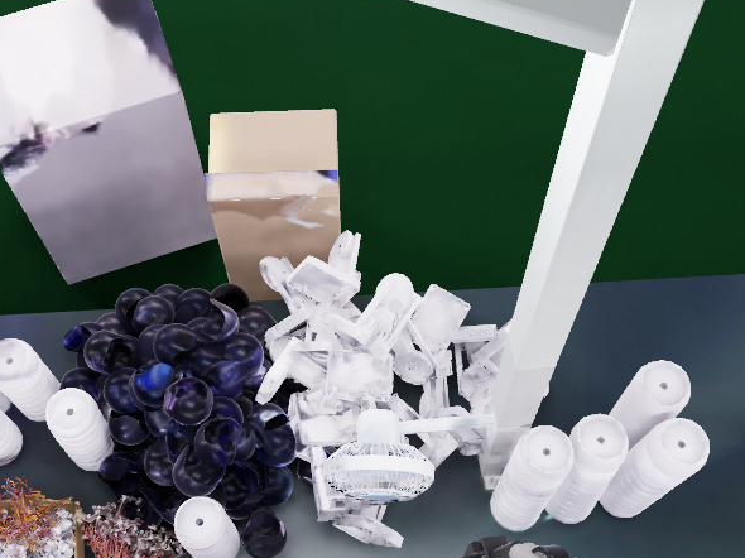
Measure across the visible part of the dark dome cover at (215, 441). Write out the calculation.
Actual size ≈ 10.5 cm
Endpoints: (209, 465), (223, 417)
Apparent size = √((223 − 209)² + (465 − 417)²) = 50 px
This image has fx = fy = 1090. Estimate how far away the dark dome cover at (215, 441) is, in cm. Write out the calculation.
Distance from the camera = focal length × actual size / apparent size = 1090 × 10.5 / 50 = 228.9 cm
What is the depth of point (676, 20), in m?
1.001
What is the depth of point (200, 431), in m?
2.260
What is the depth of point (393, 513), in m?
2.407
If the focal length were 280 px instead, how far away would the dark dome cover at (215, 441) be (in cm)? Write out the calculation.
Distance from the camera = focal length × actual size / apparent size = 280 × 10.5 / 50 = 58.8 cm
